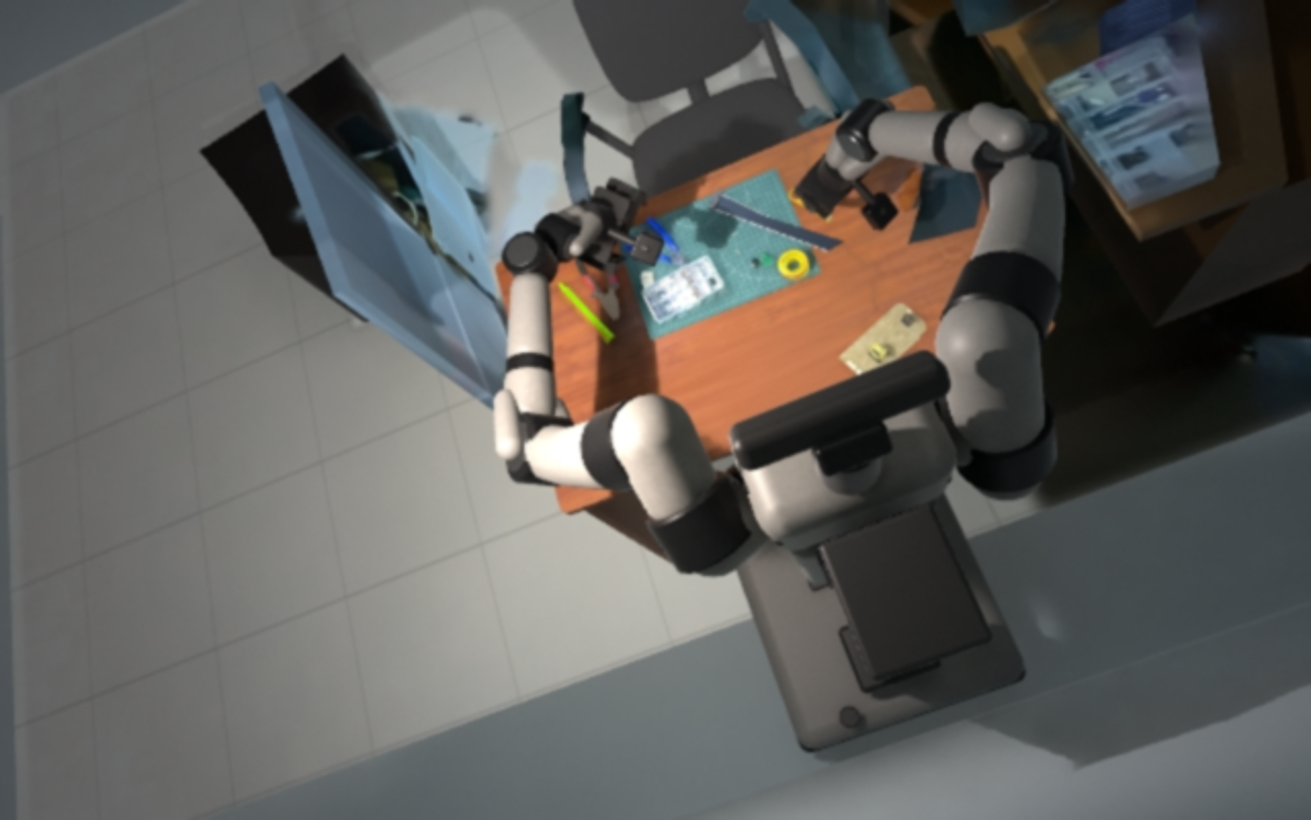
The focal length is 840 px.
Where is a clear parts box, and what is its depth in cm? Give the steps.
Pixel: (695, 279)
Edge pixels: (649, 309), (718, 272)
Size in the image = √((718 − 649)² + (309 − 272)²) = 78 px
True size ≈ 13.1 cm
Distance from the camera = focal length × true size / size in the image = 840 × 13.1 / 78 = 141.1 cm
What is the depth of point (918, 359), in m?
0.665
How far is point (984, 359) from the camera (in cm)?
69.6
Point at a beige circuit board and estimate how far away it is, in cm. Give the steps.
Pixel: (885, 349)
Edge pixels: (853, 371), (915, 314)
Size in the image = √((915 − 853)² + (371 − 314)²) = 84 px
True size ≈ 13.3 cm
Distance from the camera = focal length × true size / size in the image = 840 × 13.3 / 84 = 133.0 cm
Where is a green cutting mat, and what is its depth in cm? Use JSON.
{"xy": [752, 288], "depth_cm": 140.3}
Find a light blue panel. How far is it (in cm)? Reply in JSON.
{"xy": [386, 257], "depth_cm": 162.7}
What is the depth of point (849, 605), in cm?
74.9
